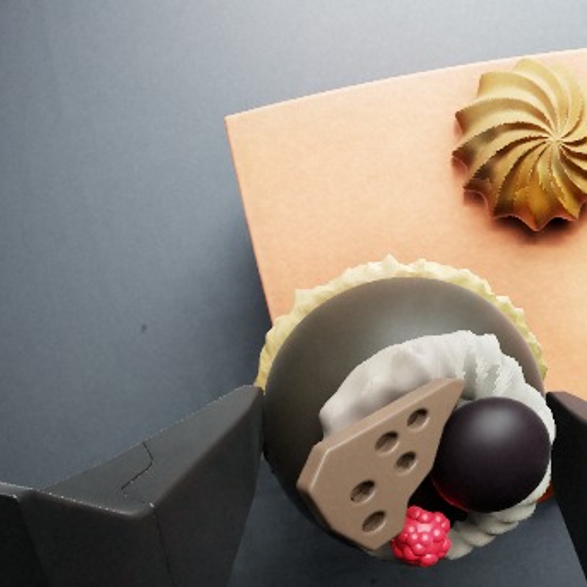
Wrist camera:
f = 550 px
[request] Tell me the distance from the viewpoint to the swirl cookie at pixel (563, 136).
[reply] ~112 mm
[request] Estimate the distance that separates the swirl cookie at pixel (563, 136) and the toy tart at pixel (440, 444).
[reply] ~80 mm
[request] Which sits further from the lens, the spot at pixel (557, 485) or the spot at pixel (574, 231)?
[reply] the spot at pixel (574, 231)
[request] distance camera the toy tart at pixel (440, 444)
[reply] ~76 mm
[request] In three-dimensional space, how far apart are the spot at pixel (507, 563) and the spot at pixel (315, 375)?
[reply] ~243 mm
